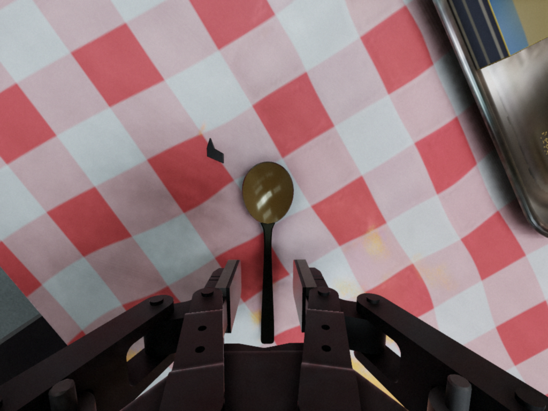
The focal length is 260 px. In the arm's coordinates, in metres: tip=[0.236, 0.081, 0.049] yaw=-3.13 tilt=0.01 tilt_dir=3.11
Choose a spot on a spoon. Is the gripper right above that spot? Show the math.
Spoon: at (262, 198)
Going straight down, the gripper lands at: (267, 256)
Offset right in the image ≈ -0.003 m
Offset up in the image ≈ 0.040 m
Image right, in the arm's axes = (cos(yaw), sin(yaw)) = (cos(-3.13), sin(-3.13)) = (-1.000, -0.012)
Image up, in the arm's axes = (-sin(yaw), cos(yaw)) = (0.012, -1.000)
Move = offset right × image right + offset up × image up = -0.003 × (-1.000, -0.012) + 0.040 × (0.012, -1.000) = (0.003, -0.040) m
New position = tip + move = (0.236, 0.081) + (0.003, -0.040) = (0.239, 0.041) m
Distance to move = √(0.003² + (-0.040)²) = 0.040 m
Lined up (within 0.02 m)? 0.040 ≥ 0.02, so no
